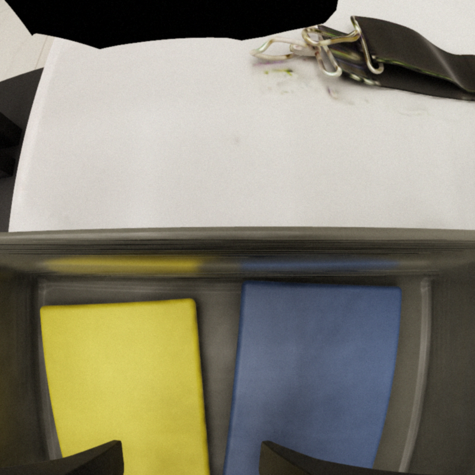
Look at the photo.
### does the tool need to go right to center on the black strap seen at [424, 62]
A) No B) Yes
B

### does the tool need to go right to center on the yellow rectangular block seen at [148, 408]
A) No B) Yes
A

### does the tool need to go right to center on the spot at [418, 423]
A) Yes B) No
A

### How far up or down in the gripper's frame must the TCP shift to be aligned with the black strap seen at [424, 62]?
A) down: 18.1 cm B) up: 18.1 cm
B

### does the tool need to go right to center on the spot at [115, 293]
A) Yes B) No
B

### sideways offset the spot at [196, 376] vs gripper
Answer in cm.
Right: 0.2 cm

